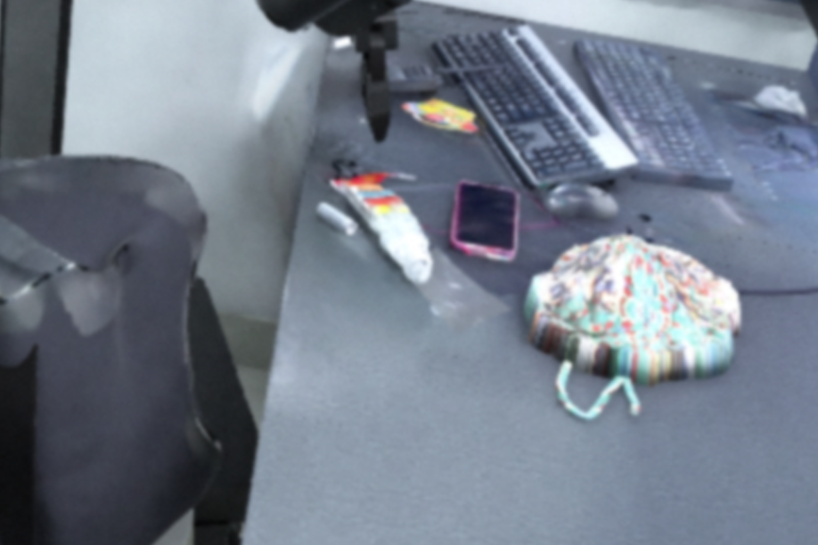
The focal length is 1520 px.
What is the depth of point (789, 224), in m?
2.080
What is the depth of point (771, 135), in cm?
231.9
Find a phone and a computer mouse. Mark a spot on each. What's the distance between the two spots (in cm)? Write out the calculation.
Phone: at (479, 226), depth ≈ 191.4 cm
Computer mouse: at (563, 192), depth ≈ 199.0 cm
Difference across the image ≈ 13.0 cm
Depth difference = 199.0 - 191.4 = 7.6 cm
Distance = √(difference across the image² + depth difference²) = √(13.0² + 7.6²) = 15.1 cm
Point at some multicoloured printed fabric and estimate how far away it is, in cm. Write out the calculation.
Location: (627, 295)
Opposite edges: (597, 240), (662, 383)
Size in pixels = √((662 - 597)² + (383 - 240)²) = 157 px
Real size ≈ 17.8 cm
Distance = focal length × real size / size in pixels = 1520 × 17.8 / 157 = 172.3 cm
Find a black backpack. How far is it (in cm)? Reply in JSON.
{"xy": [17, 338], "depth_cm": 156.0}
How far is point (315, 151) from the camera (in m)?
2.050
